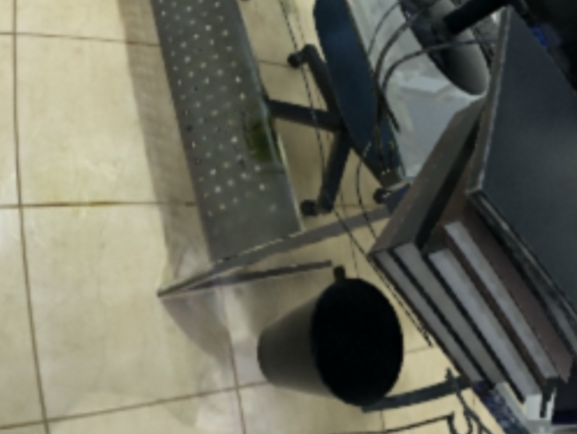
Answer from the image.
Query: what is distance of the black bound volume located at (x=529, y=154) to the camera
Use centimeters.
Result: ~47.8 centimeters
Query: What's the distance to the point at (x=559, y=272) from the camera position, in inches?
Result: ~17.8 inches
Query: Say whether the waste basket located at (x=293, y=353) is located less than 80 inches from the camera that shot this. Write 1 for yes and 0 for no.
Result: 1
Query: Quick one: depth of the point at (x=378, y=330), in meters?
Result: ~1.292 meters
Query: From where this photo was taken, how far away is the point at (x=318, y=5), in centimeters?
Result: ~116.5 centimeters
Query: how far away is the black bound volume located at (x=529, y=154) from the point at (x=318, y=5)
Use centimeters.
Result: ~81.0 centimeters
